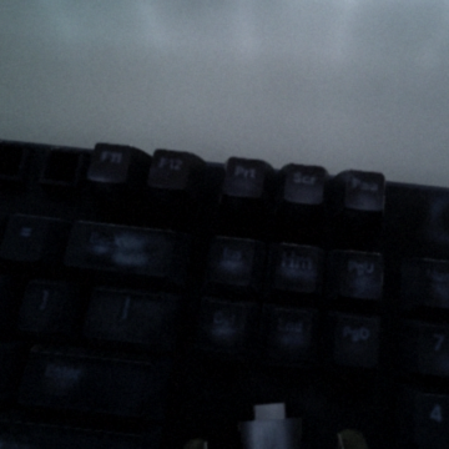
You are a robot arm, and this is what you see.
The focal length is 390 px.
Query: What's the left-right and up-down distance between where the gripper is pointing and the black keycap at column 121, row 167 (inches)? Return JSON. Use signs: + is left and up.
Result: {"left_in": 2, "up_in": 2}
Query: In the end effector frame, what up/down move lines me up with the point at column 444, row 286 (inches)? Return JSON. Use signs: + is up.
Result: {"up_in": 1}
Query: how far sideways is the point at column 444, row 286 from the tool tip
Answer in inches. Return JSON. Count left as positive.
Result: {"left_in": -2}
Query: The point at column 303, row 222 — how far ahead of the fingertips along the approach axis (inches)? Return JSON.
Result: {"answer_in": 2}
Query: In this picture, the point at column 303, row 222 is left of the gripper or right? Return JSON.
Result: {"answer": "right"}
